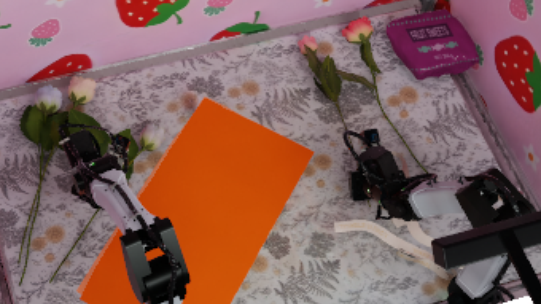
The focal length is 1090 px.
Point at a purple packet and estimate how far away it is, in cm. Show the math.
Pixel: (424, 35)
Endpoints: (394, 52), (470, 37)
Span in the image = sqrt((470 - 394)^2 + (52 - 37)^2) = 77 px
Physical span ≈ 17.5 cm
Depth = focal length * physical span / span in the image = 1090 * 17.5 / 77 = 247.7 cm
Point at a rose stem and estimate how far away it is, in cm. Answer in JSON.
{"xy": [330, 75], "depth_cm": 249.2}
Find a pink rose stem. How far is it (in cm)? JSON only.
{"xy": [358, 26], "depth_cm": 254.3}
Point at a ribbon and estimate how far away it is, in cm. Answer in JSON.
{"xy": [387, 237], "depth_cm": 231.5}
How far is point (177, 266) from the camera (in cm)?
179.8
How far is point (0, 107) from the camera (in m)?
2.46
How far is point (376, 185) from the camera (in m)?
2.19
